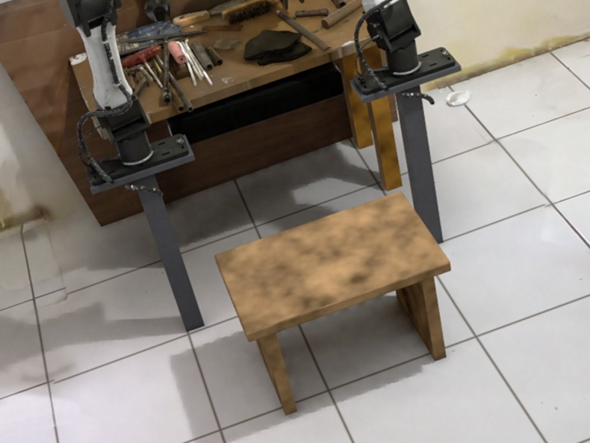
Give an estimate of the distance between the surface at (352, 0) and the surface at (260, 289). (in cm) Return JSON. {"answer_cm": 79}
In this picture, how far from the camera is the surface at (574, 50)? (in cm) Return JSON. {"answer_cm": 304}
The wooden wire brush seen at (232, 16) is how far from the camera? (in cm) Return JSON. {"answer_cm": 257}
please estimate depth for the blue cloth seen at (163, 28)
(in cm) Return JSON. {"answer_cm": 258}
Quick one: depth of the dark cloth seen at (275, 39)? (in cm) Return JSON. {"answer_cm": 244}
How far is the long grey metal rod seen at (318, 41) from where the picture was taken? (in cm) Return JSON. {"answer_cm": 243}
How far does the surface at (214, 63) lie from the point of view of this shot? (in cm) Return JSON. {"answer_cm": 245}
